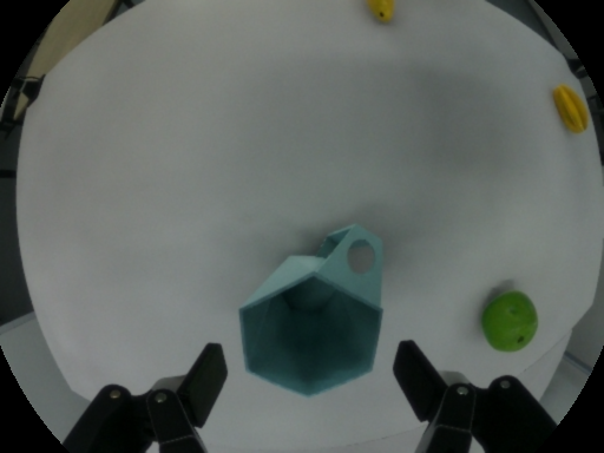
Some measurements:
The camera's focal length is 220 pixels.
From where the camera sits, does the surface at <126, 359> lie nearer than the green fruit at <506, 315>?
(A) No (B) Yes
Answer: A
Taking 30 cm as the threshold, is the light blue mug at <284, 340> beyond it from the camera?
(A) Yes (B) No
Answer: B
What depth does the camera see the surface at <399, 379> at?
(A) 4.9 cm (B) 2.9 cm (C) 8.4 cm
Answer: C
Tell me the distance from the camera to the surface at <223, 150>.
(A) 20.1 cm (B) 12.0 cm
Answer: A
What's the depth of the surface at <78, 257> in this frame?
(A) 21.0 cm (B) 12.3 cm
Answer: A
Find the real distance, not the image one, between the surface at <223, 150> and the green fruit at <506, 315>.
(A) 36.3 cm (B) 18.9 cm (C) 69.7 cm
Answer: A
